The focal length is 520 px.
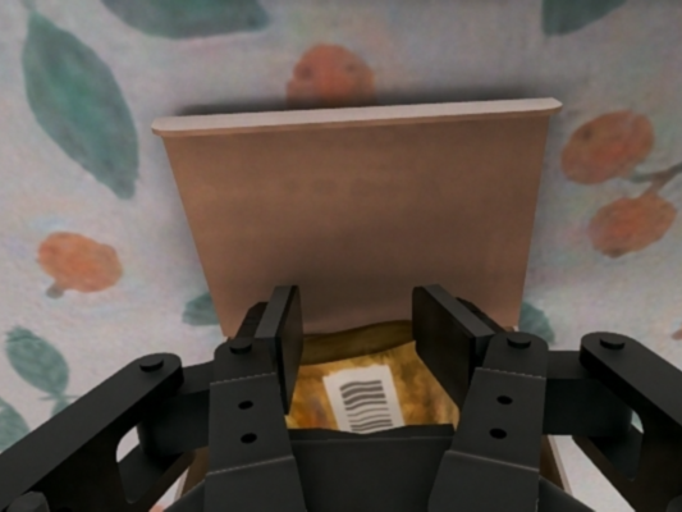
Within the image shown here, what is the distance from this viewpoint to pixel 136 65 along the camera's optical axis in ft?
0.433

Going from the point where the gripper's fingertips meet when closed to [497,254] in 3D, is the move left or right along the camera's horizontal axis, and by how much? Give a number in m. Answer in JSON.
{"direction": "right", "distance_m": 0.041}

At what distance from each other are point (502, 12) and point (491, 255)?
0.067 metres

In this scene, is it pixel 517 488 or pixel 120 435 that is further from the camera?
pixel 120 435

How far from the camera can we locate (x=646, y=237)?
0.533ft

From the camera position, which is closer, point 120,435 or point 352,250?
point 120,435

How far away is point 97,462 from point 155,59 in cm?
9.5

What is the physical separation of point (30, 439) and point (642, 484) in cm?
11.0

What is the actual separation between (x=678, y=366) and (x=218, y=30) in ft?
0.651

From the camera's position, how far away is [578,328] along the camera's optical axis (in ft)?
0.609

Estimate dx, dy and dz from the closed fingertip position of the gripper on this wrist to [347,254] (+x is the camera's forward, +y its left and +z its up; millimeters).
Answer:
(0, 4, 20)

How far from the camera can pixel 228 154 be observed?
0.137 metres

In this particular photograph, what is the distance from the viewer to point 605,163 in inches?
5.81

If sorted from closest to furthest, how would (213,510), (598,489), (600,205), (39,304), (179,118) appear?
(213,510), (179,118), (600,205), (39,304), (598,489)

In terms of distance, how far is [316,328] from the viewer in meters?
0.176

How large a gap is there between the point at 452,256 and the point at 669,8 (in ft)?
0.266

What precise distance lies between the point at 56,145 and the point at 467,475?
0.448ft

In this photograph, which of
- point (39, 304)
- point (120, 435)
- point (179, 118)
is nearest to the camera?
point (120, 435)

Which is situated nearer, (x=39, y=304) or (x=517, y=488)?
(x=517, y=488)

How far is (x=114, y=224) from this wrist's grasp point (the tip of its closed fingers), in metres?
0.081

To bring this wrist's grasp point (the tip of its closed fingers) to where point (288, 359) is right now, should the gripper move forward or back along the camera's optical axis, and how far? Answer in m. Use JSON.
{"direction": "back", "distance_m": 0.022}

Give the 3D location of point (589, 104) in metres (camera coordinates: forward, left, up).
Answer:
(0.138, -0.066, 0.040)

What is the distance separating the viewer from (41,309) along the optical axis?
0.181 m

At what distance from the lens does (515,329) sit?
0.174 m

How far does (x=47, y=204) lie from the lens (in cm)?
15.6

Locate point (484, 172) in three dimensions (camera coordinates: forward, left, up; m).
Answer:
(0.140, -0.039, 0.023)

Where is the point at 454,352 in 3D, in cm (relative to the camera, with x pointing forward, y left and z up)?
(12.8, -2.8, -2.4)
